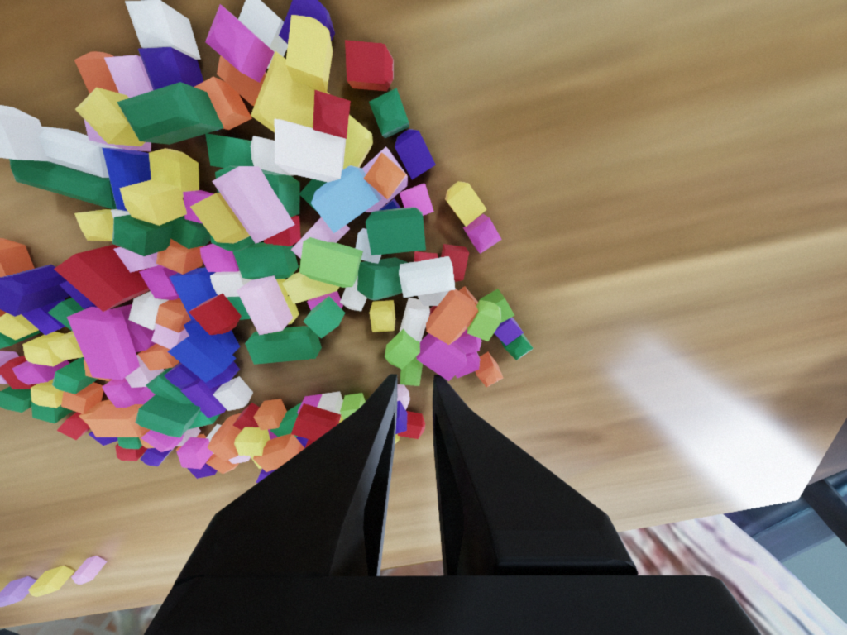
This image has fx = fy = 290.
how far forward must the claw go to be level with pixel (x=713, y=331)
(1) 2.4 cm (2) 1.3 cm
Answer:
(2)
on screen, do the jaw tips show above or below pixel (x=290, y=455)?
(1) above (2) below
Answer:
(1)
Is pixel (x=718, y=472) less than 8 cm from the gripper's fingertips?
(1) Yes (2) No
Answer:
(2)
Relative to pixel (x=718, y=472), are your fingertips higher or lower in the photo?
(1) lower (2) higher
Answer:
(2)
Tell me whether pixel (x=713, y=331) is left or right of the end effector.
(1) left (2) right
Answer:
(2)
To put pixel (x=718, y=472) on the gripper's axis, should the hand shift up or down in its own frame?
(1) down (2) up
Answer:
(1)
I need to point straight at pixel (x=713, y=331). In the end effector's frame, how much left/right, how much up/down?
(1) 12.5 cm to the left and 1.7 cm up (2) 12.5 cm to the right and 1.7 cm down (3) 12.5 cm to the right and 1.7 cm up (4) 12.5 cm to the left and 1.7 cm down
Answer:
(3)
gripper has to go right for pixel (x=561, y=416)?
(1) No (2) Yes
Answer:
(2)
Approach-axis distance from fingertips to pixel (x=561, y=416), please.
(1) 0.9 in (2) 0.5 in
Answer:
(2)
